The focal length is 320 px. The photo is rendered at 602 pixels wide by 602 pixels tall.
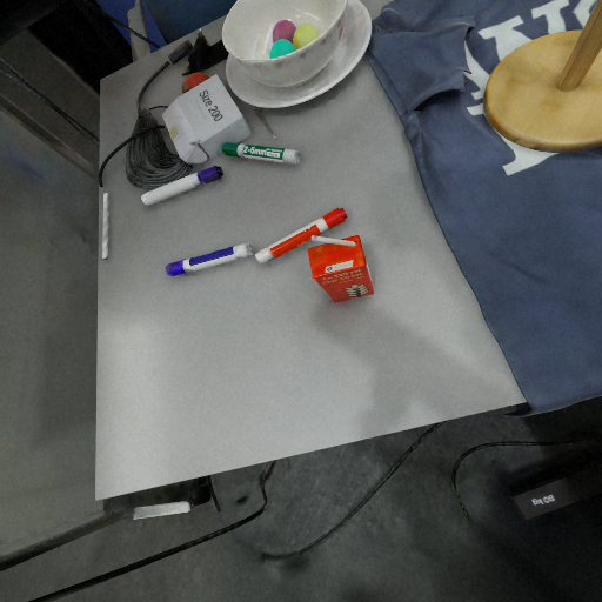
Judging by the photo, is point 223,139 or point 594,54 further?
point 223,139

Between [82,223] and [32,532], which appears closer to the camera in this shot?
[32,532]

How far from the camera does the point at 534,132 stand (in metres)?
0.34

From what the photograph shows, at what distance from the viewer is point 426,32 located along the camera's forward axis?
42.3cm

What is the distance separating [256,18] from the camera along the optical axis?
48.4 cm

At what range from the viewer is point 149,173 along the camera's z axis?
0.50m

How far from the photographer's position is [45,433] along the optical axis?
868 mm

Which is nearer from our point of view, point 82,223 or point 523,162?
point 523,162

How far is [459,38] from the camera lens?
0.39 meters

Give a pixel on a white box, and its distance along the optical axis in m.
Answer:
[198, 113], 0.480 m

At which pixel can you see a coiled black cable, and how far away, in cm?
[154,148], 52.0 cm

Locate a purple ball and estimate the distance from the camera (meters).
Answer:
[281, 31], 0.459 meters

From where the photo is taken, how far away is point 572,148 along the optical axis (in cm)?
33.5

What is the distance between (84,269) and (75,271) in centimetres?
3.8

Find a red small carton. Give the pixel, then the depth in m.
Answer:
[334, 272], 0.282 m

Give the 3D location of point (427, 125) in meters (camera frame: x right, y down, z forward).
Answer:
(0.159, -0.221, 0.399)

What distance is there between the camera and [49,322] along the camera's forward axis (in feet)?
3.21

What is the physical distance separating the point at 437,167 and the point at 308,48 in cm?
21.9

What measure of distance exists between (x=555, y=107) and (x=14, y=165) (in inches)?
55.41

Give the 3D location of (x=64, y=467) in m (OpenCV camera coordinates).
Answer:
(-0.663, 0.466, 0.887)

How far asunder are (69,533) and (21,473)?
0.653ft
